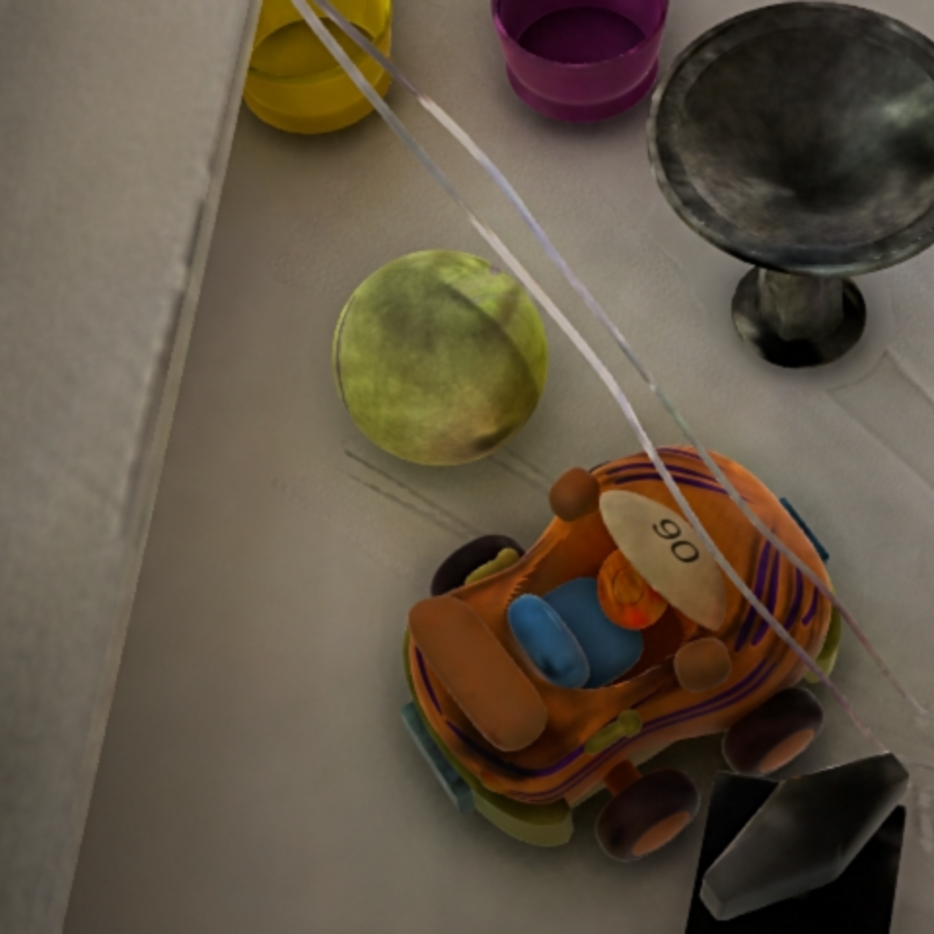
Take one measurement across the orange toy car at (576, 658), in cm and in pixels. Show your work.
Actual size ~ 9.9 cm
Endpoints: (488, 535), (692, 819)
Apparent size = sqrt((692 - 488)**2 + (819 - 535)**2) = 350 px
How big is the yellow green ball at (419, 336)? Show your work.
Actual size ~ 6.3 cm
Endpoints: (364, 281), (516, 433)
Apparent size = sqrt((516 - 364)**2 + (433 - 281)**2) = 215 px
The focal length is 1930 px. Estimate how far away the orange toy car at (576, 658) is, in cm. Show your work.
Distance from the camera = focal length * actual size / apparent size = 1930 * 9.9 / 350 = 54.6 cm
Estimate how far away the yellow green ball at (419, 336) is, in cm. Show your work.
Distance from the camera = focal length * actual size / apparent size = 1930 * 6.3 / 215 = 56.6 cm
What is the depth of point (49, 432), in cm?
51.9
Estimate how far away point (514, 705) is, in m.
0.489
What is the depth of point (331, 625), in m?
0.570
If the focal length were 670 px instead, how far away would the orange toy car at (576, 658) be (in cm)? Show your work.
Distance from the camera = focal length * actual size / apparent size = 670 * 9.9 / 350 = 19.0 cm
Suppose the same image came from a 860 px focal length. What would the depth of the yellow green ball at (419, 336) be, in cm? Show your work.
Distance from the camera = focal length * actual size / apparent size = 860 * 6.3 / 215 = 25.2 cm
